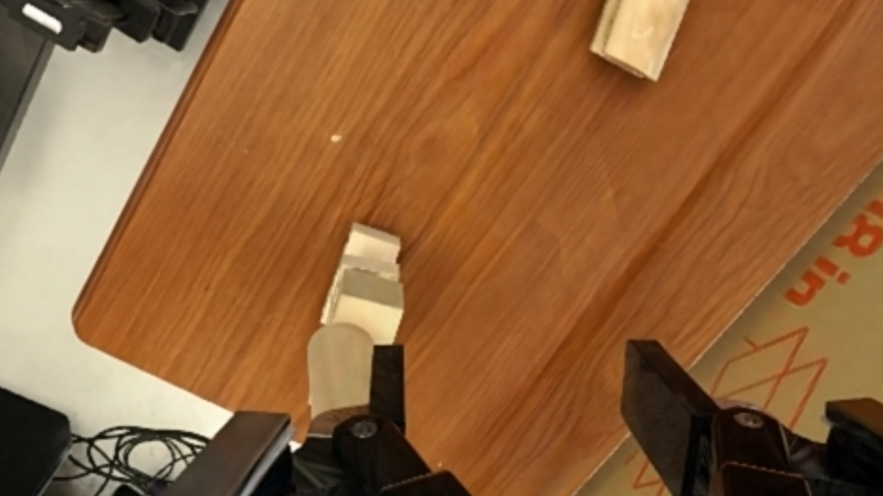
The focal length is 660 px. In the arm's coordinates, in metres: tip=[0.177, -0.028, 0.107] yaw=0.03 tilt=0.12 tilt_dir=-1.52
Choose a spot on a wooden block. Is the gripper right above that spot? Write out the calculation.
Wooden block: pixel (640, 8)
Spot straight below the gripper: (449, 160)
Offset right in the image ~ 0.084 m
Offset up in the image ~ 0.080 m
Image right, in the arm's axes = (cos(yaw), sin(yaw)) = (cos(0.03), sin(0.03)) = (1.000, 0.030)
Image up, in the arm's axes = (-sin(yaw), cos(yaw)) = (-0.030, 1.000)
Move = offset right * image right + offset up * image up = 0.084 * (1.000, 0.030) + 0.080 * (-0.030, 1.000) = (0.082, 0.083) m
Goal = tip + move = (0.177, -0.028) + (0.082, 0.083) = (0.259, 0.055) m
Distance to move = sqrt(0.082**2 + 0.083**2) = 0.117 m
Lined up (within 0.02 m)? 0.117 >= 0.02, so no
